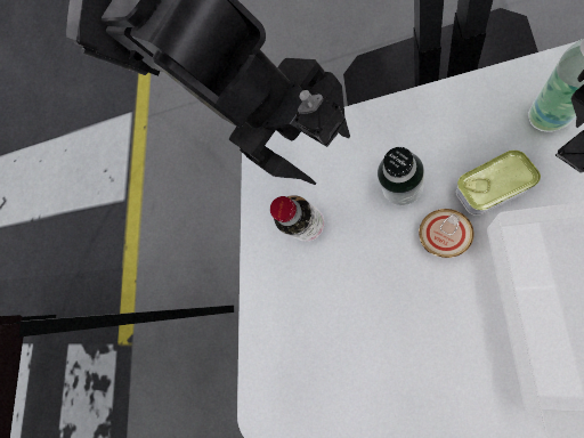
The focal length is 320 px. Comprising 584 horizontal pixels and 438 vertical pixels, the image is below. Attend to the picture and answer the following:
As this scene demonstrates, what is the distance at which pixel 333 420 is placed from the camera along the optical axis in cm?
51.7

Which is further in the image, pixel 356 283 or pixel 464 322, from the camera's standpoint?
pixel 356 283

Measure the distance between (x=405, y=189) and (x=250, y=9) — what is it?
1818mm

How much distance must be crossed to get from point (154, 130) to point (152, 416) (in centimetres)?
151.7

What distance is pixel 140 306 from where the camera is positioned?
5.469ft

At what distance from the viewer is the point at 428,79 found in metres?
0.87

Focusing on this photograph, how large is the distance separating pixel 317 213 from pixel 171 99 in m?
1.70

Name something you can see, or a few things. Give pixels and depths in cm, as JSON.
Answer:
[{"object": "yellow topped tin can", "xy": [509, 169], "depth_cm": 46.0}, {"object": "dark bottle", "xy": [411, 183], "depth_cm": 45.4}, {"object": "red capped bottle", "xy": [306, 212], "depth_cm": 50.5}]

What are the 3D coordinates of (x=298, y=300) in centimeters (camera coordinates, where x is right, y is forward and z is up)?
(1.1, 58.0, -14.8)

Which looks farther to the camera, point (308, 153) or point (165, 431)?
point (165, 431)

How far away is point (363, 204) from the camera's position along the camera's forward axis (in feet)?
1.88

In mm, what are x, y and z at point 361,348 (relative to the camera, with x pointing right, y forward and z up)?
(113, 525, -212)

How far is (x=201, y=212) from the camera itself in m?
1.65

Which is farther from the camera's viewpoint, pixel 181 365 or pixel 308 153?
pixel 181 365

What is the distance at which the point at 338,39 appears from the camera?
1560mm

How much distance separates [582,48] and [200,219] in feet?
5.00

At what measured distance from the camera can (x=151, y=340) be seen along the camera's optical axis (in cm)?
159.9

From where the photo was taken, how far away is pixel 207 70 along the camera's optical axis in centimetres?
24.6
